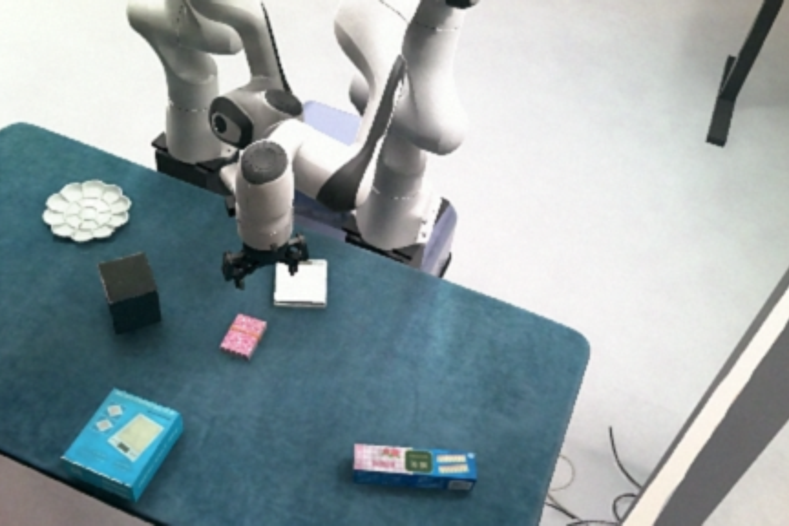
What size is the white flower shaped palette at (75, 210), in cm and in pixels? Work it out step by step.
Real size ~ 16.2 cm
Edges: (46, 210), (126, 210)
Size in the image = 126 - 46 = 80 px
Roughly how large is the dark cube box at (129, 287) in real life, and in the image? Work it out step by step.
Real size ~ 13.6 cm
Edges: (121, 257), (140, 326)
Size in the image = sqrt((140 - 121)**2 + (326 - 257)**2) = 72 px
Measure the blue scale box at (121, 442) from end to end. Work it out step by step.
Real size ~ 16.3 cm
Edges: (94, 485), (149, 401)
Size in the image = sqrt((149 - 94)**2 + (485 - 401)**2) = 100 px
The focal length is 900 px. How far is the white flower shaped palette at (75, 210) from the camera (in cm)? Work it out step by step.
Distance = focal length * real size / size in the image = 900 * 16.2 / 80 = 182.2 cm
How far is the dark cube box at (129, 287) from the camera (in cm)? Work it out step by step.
Distance = focal length * real size / size in the image = 900 * 13.6 / 72 = 170.0 cm
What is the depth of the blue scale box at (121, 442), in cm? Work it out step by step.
Distance = focal length * real size / size in the image = 900 * 16.3 / 100 = 146.7 cm
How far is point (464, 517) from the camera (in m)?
1.542
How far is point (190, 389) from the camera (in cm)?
165.2
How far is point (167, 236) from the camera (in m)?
1.894
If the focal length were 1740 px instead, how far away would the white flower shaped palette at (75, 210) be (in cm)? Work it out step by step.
Distance = focal length * real size / size in the image = 1740 * 16.2 / 80 = 352.4 cm
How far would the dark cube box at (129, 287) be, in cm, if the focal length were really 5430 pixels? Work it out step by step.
Distance = focal length * real size / size in the image = 5430 * 13.6 / 72 = 1025.7 cm
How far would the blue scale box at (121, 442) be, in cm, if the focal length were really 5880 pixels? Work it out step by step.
Distance = focal length * real size / size in the image = 5880 * 16.3 / 100 = 958.4 cm
